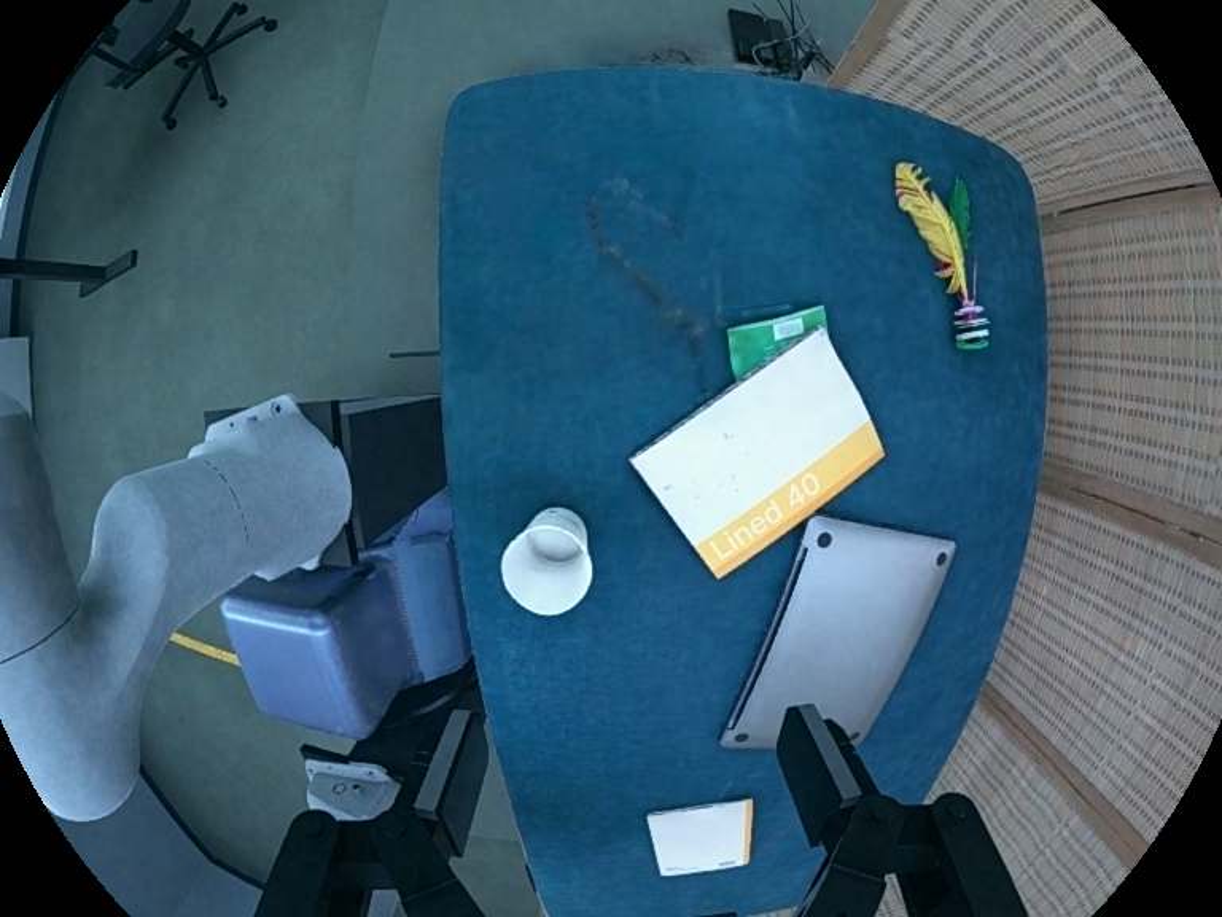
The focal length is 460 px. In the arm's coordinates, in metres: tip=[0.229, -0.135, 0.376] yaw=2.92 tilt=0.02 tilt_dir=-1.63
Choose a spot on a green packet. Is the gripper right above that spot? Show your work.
Green packet: at (770, 335)
Going straight down, the gripper lands at: (619, 480)
Offset right in the picture ≈ 0.130 m
Offset up in the picture ≈ 0.132 m
Picture right, in the arm's axes = (cos(yaw), sin(yaw)) = (cos(2.92), sin(2.92)) = (-0.976, 0.220)
Picture up, in the arm's axes = (-sin(yaw), cos(yaw)) = (-0.220, -0.976)
Move = offset right × picture right + offset up × picture up = 0.130 × (-0.976, 0.220) + 0.132 × (-0.220, -0.976) = (-0.156, -0.100) m
New position = tip + move = (0.229, -0.135) + (-0.156, -0.100) = (0.073, -0.235) m
Length of the move = √((-0.156)² + (-0.100)²) = 0.185 m
Lined up (within 0.02 m)? 0.185 ≥ 0.02, so no
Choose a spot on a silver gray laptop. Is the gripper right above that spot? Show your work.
Silver gray laptop: at (844, 616)
Going straight down, the gripper lands at: (619, 480)
Offset right in the picture ≈ 0.238 m
Offset up in the picture ≈ -0.146 m
Picture right, in the arm's axes = (cos(yaw), sin(yaw)) = (cos(2.92), sin(2.92)) = (-0.976, 0.220)
Picture up, in the arm's axes = (-sin(yaw), cos(yaw)) = (-0.220, -0.976)
Move = offset right × picture right + offset up × picture up = 0.238 × (-0.976, 0.220) + (-0.146) × (-0.220, -0.976) = (-0.200, 0.195) m
New position = tip + move = (0.229, -0.135) + (-0.200, 0.195) = (0.029, 0.060) m
Length of the move = √((-0.200)² + 0.195²) = 0.279 m
Lined up (within 0.02 m)? 0.279 ≥ 0.02, so no
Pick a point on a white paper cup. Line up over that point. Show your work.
White paper cup: at (548, 586)
Going straight down, the gripper lands at: (619, 480)
Offset right in the picture ≈ -0.061 m
Offset up in the picture ≈ -0.083 m
Picture right, in the arm's axes = (cos(yaw), sin(yaw)) = (cos(2.92), sin(2.92)) = (-0.976, 0.220)
Picture up, in the arm's axes = (-sin(yaw), cos(yaw)) = (-0.220, -0.976)
Move = offset right × picture right + offset up × picture up = -0.061 × (-0.976, 0.220) + (-0.083) × (-0.220, -0.976) = (0.078, 0.068) m
New position = tip + move = (0.229, -0.135) + (0.078, 0.068) = (0.307, -0.067) m
Length of the move = √(0.078² + 0.068²) = 0.103 m
Lined up to begin with (within 0.02 m)? 0.103 ≥ 0.02, so no
